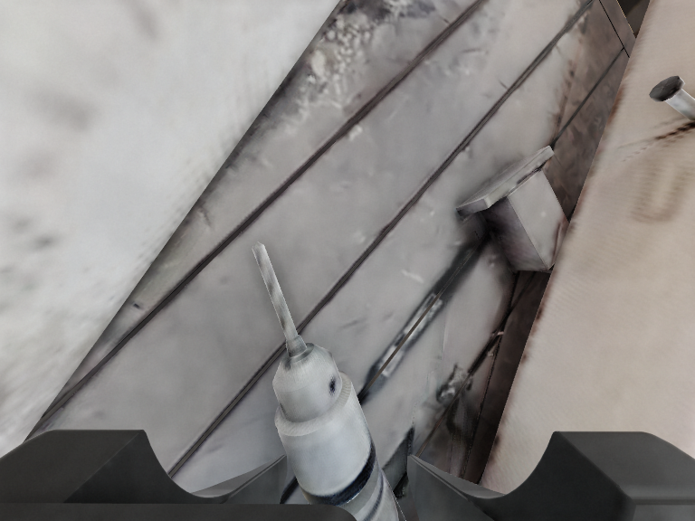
The axial distance from the jaws to the small metal bracket is 2.5 inches.
Depth-wise, along the approach, point (692, 204) lies in front of the fingers by 0.6 inches.
The sideways and vertical offset from the gripper's axis to the small metal bracket is 5.6 inches to the right and 5.9 inches up.
Looking down the gripper's axis, the fingertips are behind point (647, 305) by 0.4 inches.
The approach-axis offset between the TCP and point (690, 151) is 1.0 inches.
The gripper's vertical error to point (690, 151), expressed in its own frame, is 6.9 inches up.
Point (690, 151) is positioned to the gripper's right.
